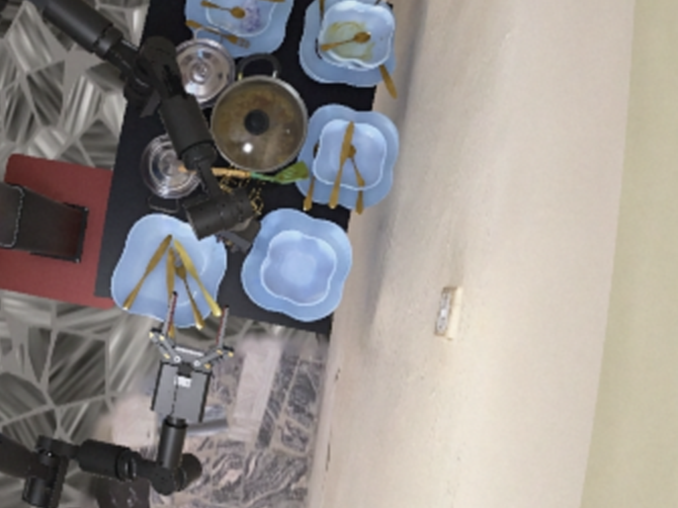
- Compute the depth of the blue bowl at pixel (x=365, y=158) in camera coordinates. A rough figure will do.
- 1.8 meters
- How much is the distance from the blue plate at pixel (x=209, y=254) to the spot at pixel (x=69, y=233)? A rough figure will do.
- 0.7 meters
- Check the photo: how much farther is the spot at pixel (x=71, y=193) than the spot at pixel (x=264, y=304)? A rough figure will do.
- 0.6 meters
- Would you say the blue plate at pixel (x=209, y=254) sits under 4 meters away from the camera?
- yes
- I'd like the distance from the camera to the spot at pixel (x=193, y=217). A rough figure will do.
- 1.2 meters
- The spot at pixel (x=88, y=243) or the spot at pixel (x=5, y=231), which one's closer?
- the spot at pixel (x=5, y=231)
- the depth at the spot at pixel (x=239, y=55)? A rough figure will do.
- 1.8 meters
- I want to know how far the spot at pixel (x=69, y=233) is from the camera. A rough figure will do.
- 2.2 meters
